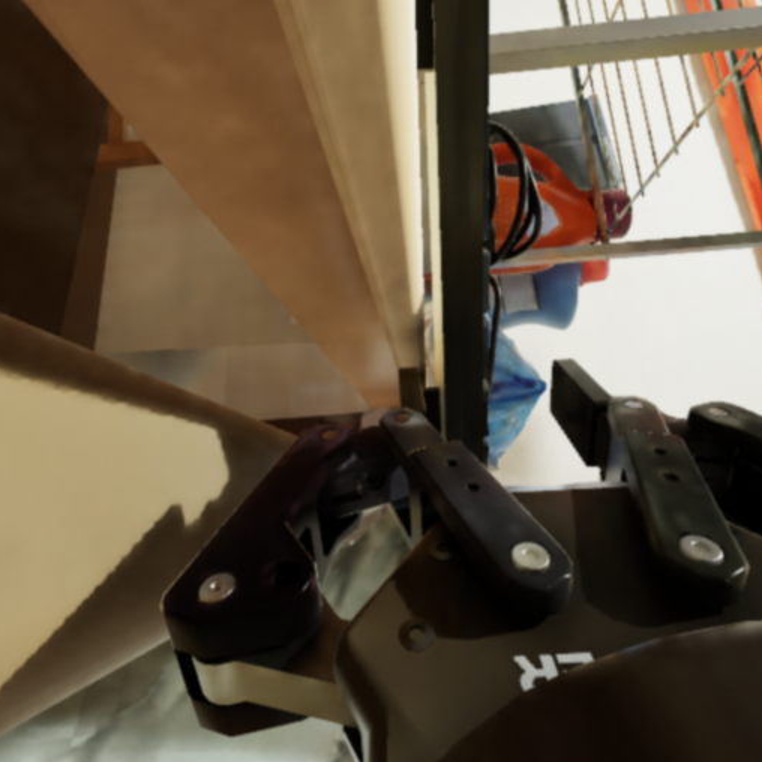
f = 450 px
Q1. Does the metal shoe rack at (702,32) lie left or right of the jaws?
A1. right

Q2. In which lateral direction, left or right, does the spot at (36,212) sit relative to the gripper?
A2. left

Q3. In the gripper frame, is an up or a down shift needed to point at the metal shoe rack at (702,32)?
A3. up

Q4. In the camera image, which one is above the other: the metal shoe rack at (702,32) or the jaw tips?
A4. the metal shoe rack at (702,32)

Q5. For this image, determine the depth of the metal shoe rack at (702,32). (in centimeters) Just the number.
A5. 24.9

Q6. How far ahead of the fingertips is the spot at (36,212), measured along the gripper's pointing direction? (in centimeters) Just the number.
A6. 24.1

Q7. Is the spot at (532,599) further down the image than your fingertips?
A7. yes

